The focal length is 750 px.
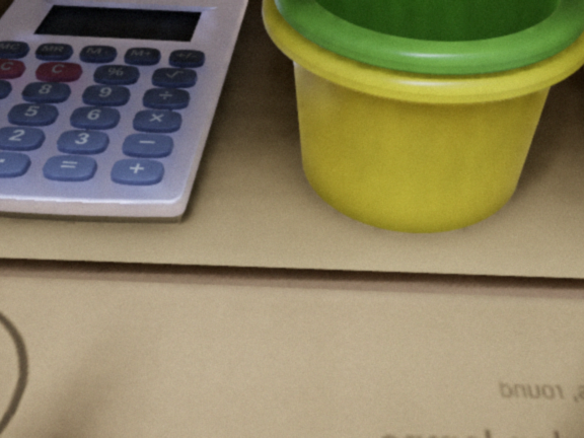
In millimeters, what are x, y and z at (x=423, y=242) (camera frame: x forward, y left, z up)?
(130, -23, -4)

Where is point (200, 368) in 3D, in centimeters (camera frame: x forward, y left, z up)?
(11.3, 1.4, -2.2)

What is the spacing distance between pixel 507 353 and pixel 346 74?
0.049m

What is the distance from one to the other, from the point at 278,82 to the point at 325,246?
5.2 centimetres

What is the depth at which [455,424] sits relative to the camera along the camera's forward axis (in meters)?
0.104

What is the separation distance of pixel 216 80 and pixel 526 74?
2.80 inches

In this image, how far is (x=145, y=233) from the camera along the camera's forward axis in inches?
5.23

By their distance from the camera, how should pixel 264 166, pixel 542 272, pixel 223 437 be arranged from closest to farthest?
pixel 223 437, pixel 542 272, pixel 264 166

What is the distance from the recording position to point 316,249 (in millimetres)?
129

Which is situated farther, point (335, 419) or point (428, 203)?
point (428, 203)

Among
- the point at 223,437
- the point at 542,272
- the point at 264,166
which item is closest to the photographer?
the point at 223,437

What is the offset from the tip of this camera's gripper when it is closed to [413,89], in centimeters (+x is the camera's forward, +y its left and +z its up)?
(3.9, -1.4, 2.3)

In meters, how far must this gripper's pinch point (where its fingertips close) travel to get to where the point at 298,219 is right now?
0.069

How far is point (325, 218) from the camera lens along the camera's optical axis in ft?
0.443

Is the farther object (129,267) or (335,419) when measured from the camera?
(129,267)

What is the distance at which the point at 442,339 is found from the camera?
11.6 cm

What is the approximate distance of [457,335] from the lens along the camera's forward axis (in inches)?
4.59

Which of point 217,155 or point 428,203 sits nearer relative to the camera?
point 428,203

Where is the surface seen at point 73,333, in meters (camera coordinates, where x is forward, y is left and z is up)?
(0.119, 0.034, -0.018)

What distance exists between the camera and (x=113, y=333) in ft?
0.390

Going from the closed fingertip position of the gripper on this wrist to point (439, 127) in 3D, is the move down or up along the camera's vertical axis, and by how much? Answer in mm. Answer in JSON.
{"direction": "up", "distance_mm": 19}

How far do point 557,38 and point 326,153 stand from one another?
0.042 m

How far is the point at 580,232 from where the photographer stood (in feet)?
0.431

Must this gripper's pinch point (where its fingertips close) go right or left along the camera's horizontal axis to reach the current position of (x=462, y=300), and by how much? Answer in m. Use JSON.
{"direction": "right", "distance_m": 0.025}

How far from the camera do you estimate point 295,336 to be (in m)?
0.117

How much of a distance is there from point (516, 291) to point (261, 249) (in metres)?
0.044

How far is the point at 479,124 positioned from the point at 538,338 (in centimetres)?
3.5
